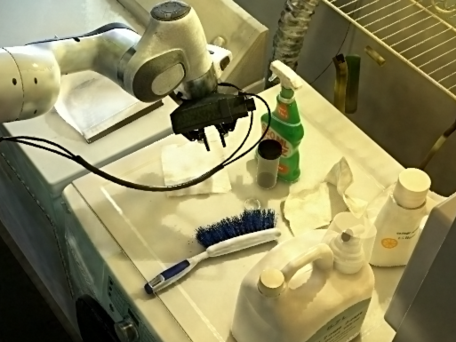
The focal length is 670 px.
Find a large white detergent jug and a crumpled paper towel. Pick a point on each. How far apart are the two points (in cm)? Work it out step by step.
Large white detergent jug: pixel (286, 328), depth ~ 105.0 cm
Crumpled paper towel: pixel (334, 202), depth ~ 143.6 cm
Difference across the image ~ 24.5 cm
Depth difference = 143.6 - 105.0 = 38.6 cm
Distance = sqrt(difference across the image**2 + depth difference**2) = sqrt(24.5**2 + 38.6**2) = 45.7 cm
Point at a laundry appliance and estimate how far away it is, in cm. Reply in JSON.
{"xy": [43, 243], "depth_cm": 198.1}
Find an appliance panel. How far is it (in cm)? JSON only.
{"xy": [93, 240], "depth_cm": 135.0}
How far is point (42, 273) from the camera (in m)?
2.305
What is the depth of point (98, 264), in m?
1.363
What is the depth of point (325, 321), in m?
1.067
